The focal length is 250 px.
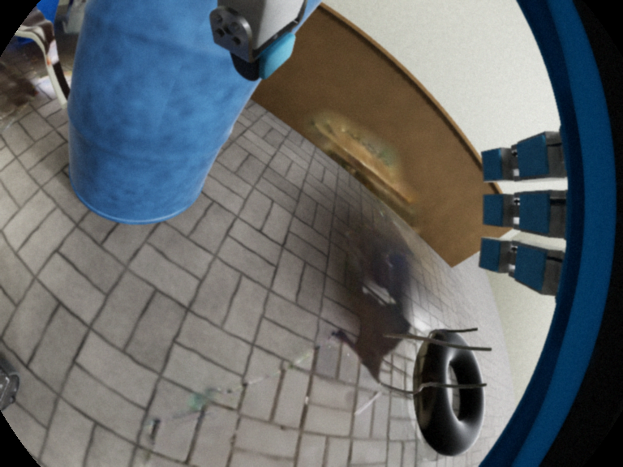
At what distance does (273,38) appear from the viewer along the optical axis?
0.078m

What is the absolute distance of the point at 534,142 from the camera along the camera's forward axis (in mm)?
95

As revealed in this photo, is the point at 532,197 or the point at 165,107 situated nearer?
the point at 532,197

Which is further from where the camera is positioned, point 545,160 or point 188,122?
point 188,122

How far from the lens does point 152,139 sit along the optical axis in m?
0.459

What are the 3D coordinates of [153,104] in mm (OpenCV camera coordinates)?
(-326, -267, 387)

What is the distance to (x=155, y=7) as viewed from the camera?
0.746 feet

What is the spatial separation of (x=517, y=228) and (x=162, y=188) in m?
0.760

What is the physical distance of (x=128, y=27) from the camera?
23.4 centimetres

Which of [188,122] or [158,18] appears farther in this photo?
[188,122]

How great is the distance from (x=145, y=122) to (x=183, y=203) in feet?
1.312

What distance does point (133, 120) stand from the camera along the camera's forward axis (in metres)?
0.395

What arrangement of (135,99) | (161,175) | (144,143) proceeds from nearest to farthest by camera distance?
(135,99) < (144,143) < (161,175)

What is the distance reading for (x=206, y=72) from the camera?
0.390m

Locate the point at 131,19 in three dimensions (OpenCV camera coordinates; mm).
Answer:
(-312, -372, 228)

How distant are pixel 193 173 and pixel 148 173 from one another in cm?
15.9

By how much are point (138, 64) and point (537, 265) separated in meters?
0.600

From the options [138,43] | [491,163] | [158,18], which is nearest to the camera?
[491,163]

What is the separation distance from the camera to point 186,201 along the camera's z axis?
30.85 inches

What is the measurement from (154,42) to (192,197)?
59.9 cm

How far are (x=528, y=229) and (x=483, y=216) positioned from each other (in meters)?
0.052

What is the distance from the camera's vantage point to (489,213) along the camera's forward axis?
0.151 m

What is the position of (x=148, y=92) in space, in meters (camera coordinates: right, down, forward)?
(-0.324, -0.282, 0.360)
